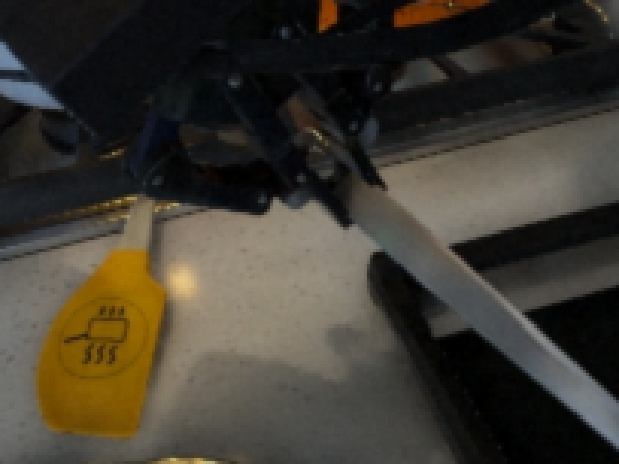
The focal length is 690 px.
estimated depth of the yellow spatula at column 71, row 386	35.2cm
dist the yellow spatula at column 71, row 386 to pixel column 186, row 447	7.0cm
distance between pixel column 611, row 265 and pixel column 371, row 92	21.5cm
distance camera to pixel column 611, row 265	41.6cm
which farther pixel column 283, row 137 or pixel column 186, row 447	pixel column 186, row 447
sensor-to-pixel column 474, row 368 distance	34.1cm
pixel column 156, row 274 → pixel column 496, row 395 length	20.6cm
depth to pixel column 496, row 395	33.0cm
